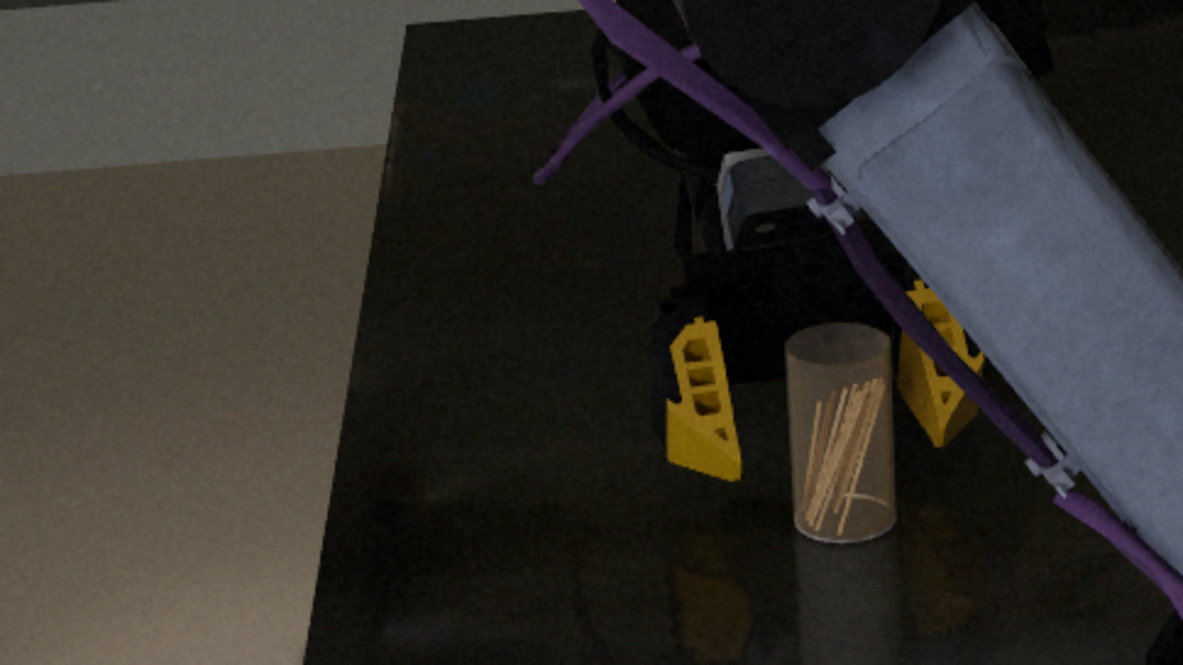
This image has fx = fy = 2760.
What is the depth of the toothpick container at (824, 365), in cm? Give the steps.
Real size: about 8.9 cm
Edges: (837, 323), (844, 542)
Size in pixels = sqrt((844 - 837)^2 + (542 - 323)^2) = 219 px
Distance from the camera = focal length * real size / size in pixels = 2760 * 8.9 / 219 = 112.2 cm
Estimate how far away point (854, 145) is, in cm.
68.3
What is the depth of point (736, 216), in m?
1.100
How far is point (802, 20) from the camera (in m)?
0.652
